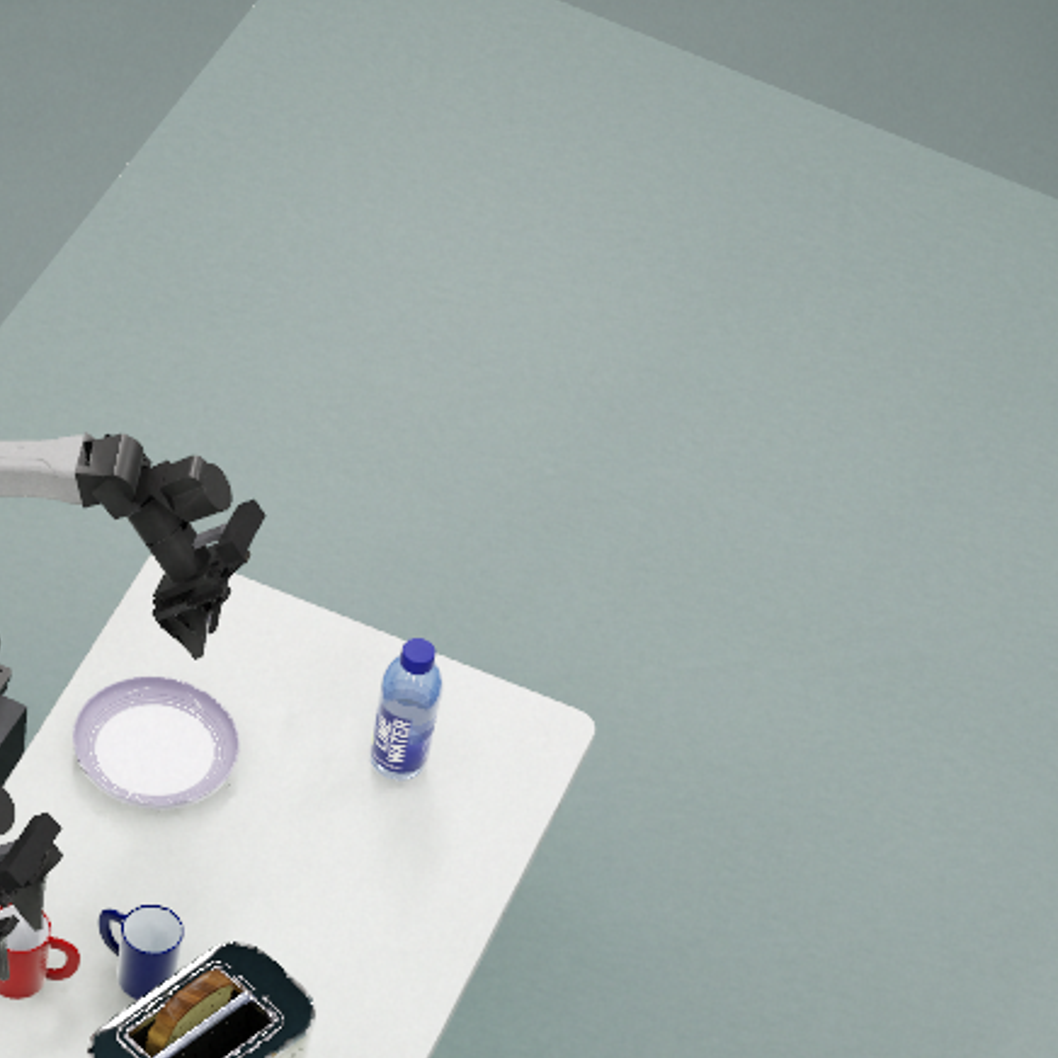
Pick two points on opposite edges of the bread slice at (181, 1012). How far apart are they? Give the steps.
True size ~ 10.9 cm
Opposite edges: (148, 1036), (230, 977)
Size in pixels = sqrt((230 - 148)**2 + (1036 - 977)**2) = 101 px
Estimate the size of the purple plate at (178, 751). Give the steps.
True size ~ 19.9 cm
Opposite edges: (73, 743), (239, 743)
Size in pixels = 239 - 73 = 166 px
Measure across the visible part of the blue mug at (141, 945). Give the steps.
True size ~ 8.4 cm
Opposite edges: (116, 955), (184, 929)
Size in pixels = sqrt((184 - 116)**2 + (955 - 929)**2) = 73 px
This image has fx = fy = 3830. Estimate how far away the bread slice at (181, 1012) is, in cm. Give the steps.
Distance = focal length * true size / size in pixels = 3830 * 10.9 / 101 = 413.3 cm
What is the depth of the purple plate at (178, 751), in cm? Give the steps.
Distance = focal length * true size / size in pixels = 3830 * 19.9 / 166 = 459.1 cm
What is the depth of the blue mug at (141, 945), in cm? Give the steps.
Distance = focal length * true size / size in pixels = 3830 * 8.4 / 73 = 440.7 cm
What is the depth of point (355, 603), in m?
5.882
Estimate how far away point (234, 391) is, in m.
6.119
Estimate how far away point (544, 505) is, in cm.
606.6
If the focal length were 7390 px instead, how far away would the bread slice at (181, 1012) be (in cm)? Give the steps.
Distance = focal length * true size / size in pixels = 7390 * 10.9 / 101 = 797.5 cm
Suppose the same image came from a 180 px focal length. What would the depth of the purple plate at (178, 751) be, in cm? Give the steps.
Distance = focal length * true size / size in pixels = 180 * 19.9 / 166 = 21.6 cm
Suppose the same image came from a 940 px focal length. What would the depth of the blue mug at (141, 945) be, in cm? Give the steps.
Distance = focal length * true size / size in pixels = 940 * 8.4 / 73 = 108.2 cm
